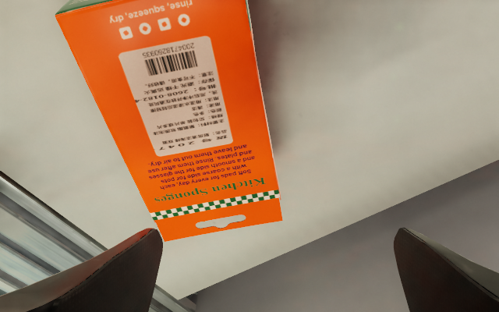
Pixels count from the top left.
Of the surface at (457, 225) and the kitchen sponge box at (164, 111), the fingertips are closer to the kitchen sponge box.
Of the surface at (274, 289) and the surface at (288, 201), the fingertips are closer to the surface at (288, 201).
